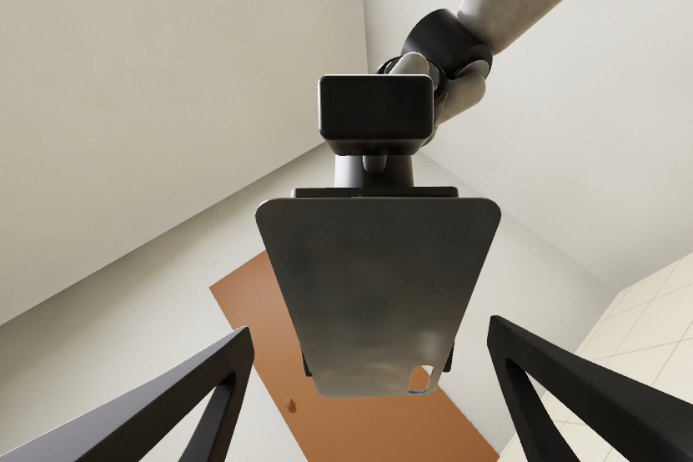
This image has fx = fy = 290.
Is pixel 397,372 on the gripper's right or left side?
Right
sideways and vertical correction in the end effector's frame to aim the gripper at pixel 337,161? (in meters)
0.022 meters to the left, 0.043 meters up
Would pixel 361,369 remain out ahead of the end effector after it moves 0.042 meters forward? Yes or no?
No
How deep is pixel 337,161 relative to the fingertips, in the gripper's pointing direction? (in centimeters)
Around 12.4 centimeters
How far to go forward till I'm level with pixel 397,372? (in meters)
Around 0.031 meters
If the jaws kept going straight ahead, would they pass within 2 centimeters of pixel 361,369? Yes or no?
No
